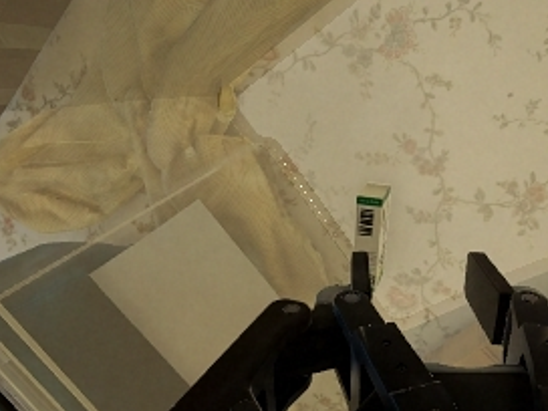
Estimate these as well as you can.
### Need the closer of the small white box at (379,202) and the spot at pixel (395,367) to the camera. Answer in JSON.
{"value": "spot at pixel (395,367)"}

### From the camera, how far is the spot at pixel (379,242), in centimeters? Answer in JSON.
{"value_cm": 33.9}

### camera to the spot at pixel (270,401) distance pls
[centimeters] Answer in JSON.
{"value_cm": 10.2}

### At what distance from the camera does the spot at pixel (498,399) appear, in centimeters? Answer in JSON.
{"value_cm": 7.7}

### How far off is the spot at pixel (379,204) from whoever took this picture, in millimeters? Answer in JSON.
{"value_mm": 325}

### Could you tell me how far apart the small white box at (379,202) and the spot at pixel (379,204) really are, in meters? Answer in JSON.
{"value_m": 0.002}

